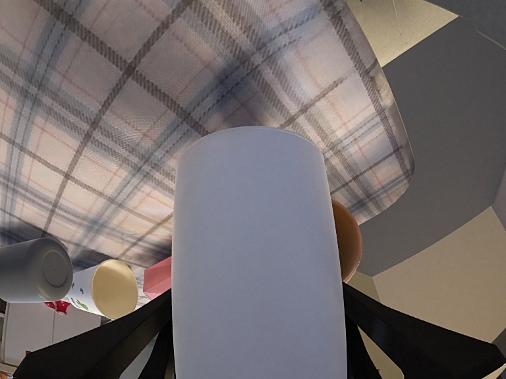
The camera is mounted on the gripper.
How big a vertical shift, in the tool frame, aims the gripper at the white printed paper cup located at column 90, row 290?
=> 3.6in down
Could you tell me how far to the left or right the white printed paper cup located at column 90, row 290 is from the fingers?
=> 7.0in to the left
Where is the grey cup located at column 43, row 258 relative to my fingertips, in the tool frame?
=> 8.3in to the left, 1.7in down and 2.5in forward
